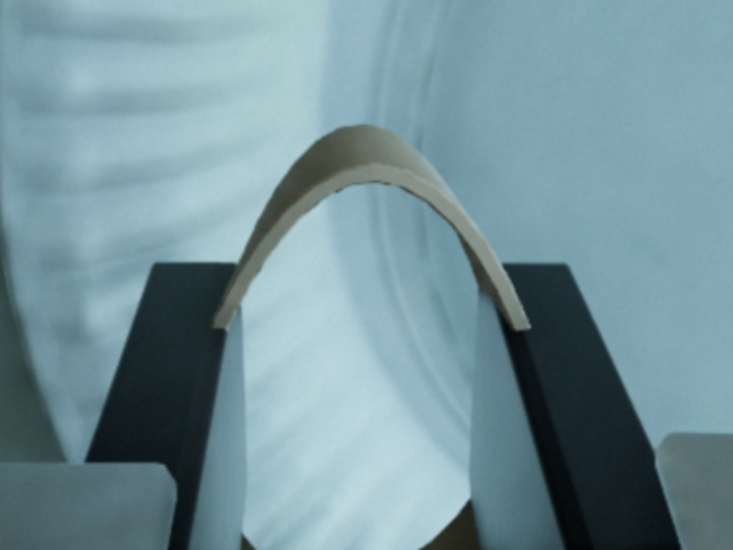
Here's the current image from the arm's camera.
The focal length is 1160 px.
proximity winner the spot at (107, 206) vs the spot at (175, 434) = spot at (175, 434)
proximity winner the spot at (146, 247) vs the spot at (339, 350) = spot at (146, 247)
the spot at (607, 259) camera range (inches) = 5.6
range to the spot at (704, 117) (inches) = 5.3
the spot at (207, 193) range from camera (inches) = 5.1
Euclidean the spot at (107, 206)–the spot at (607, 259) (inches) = 2.4
